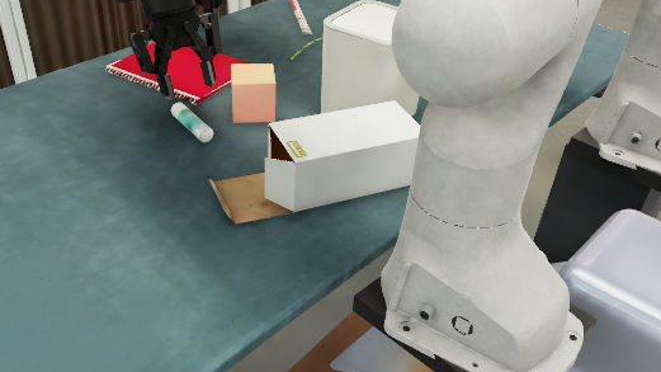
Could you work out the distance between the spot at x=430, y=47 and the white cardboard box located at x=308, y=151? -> About 399 mm
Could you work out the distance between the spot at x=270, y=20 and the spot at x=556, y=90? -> About 906 mm
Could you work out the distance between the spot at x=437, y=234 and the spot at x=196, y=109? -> About 570 mm
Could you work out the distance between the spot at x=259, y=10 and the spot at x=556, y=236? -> About 776 mm
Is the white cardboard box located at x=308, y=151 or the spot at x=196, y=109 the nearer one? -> The white cardboard box located at x=308, y=151
